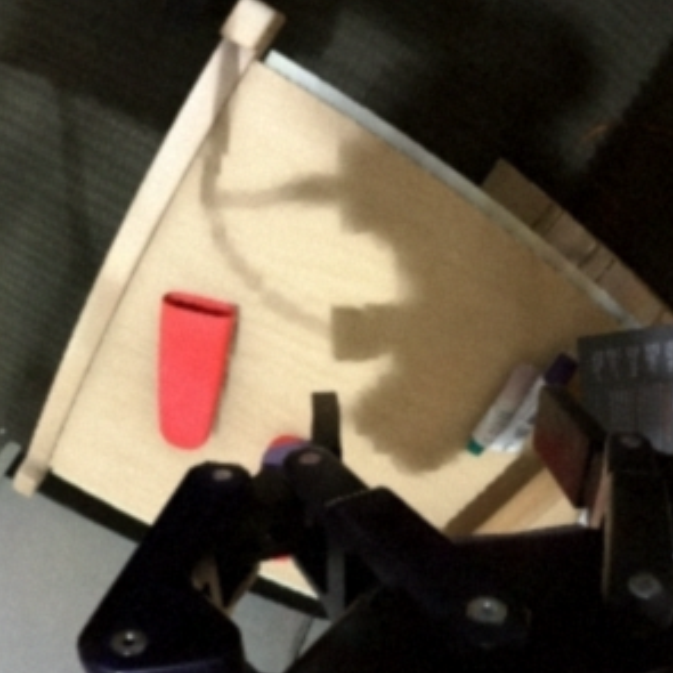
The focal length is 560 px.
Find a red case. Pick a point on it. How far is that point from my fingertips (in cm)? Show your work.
Where the fingertips would meet: at (436, 409), depth ≈ 16.7 cm
Red case: at (183, 423), depth ≈ 33.6 cm
Forward = object depth − fingertip depth = 33.6 − 16.7 = 16.9 cm
Right of the fingertips ≈ -12.0 cm
Down from the fingertips ≈ 3.2 cm
Total distance = √(forward² + right² + down²) = √(16.9² + (-12.0)² + 3.2²) = 21.0 cm
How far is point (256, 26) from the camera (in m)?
0.23
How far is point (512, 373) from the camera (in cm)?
33.0
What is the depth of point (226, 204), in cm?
28.8
